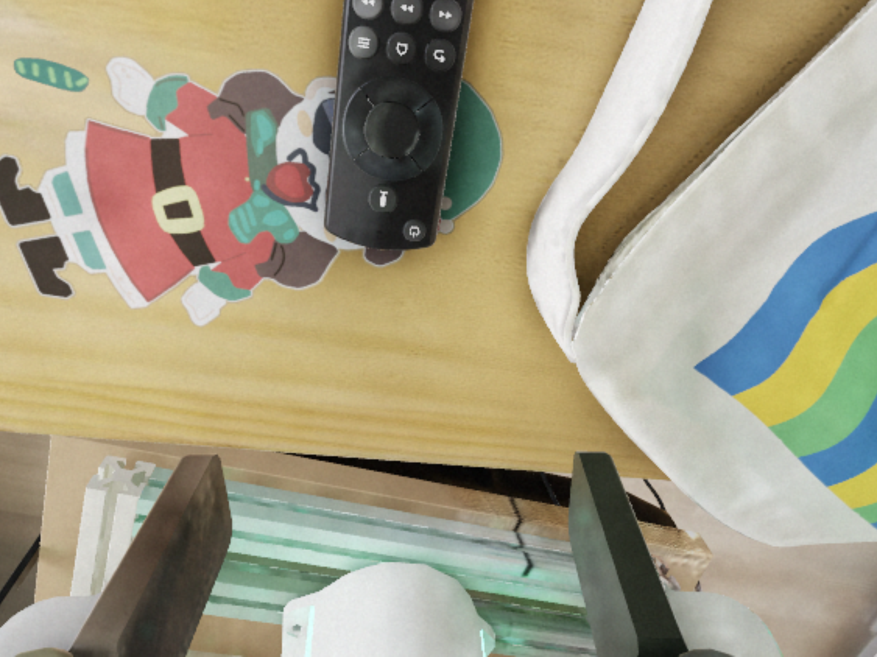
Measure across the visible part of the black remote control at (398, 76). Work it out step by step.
True size ≈ 3.6 cm
Opposite edges: (338, 71), (460, 82)
Size in pixels = sqrt((460 - 338)^2 + (82 - 71)^2) = 122 px
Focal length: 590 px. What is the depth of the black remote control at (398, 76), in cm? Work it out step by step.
Depth = focal length * true size / size in pixels = 590 * 3.6 / 122 = 17.4 cm
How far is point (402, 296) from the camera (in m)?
0.215
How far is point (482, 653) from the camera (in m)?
0.490
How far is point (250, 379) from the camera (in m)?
0.221
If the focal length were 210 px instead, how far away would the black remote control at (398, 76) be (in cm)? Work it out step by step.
Depth = focal length * true size / size in pixels = 210 * 3.6 / 122 = 6.2 cm
